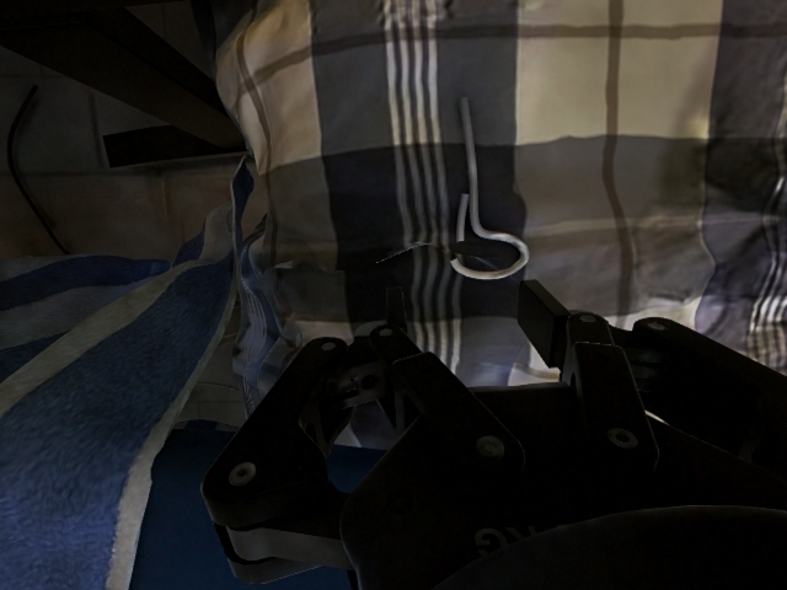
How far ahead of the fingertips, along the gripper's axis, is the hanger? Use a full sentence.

Projected onto the approach axis, the distance from the fingertips to the hanger comes to 14.8 centimeters.

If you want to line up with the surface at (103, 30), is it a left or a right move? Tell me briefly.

Measured against the claw, the surface at (103, 30) lies left.

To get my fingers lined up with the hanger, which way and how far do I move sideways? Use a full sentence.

The TCP must translate sideways to align with the hanger, by 3.4 centimeters to the right.

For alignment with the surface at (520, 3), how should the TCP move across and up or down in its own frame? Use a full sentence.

Pointing the fingers straight at the surface at (520, 3) calls for a shift of 6.6 centimeters to the right and 15.7 centimeters up.

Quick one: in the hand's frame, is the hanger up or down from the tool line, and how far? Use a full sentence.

In the tool frame, the up-or-down offset from the tool line to the hanger is 4.0 centimeters up.

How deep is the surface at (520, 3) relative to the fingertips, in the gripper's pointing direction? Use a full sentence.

The forward offset of the surface at (520, 3) from the gripper's fingertips along the approach axis is 18.4 centimeters.

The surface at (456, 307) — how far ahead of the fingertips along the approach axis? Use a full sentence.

To be level with the surface at (456, 307), the gripper must still advance 14.8 centimeters.

